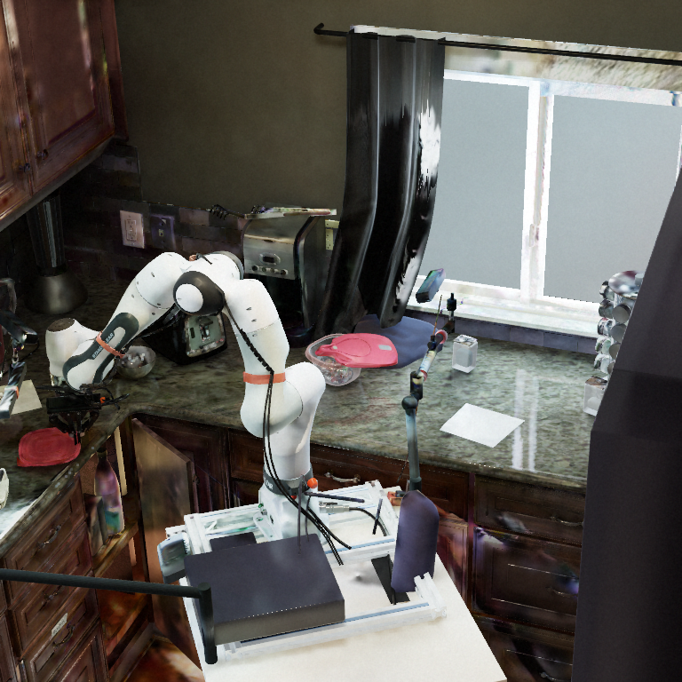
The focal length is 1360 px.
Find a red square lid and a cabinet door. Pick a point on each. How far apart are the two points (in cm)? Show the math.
Red square lid: pixel (61, 444), depth: about 352.6 cm
Cabinet door: pixel (60, 118), depth: about 376.5 cm
Gap across the image: about 88.3 cm
Depth gap = 376.5 - 352.6 = 23.9 cm
Distance = sqrt(gap across the image^2 + depth gap^2) = sqrt(88.3^2 + 23.9^2) = 91.5 cm
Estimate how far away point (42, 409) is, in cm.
371.4
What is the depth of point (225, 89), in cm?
390.4
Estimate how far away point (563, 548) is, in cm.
349.4
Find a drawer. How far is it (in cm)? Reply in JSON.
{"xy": [549, 588], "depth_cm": 355.6}
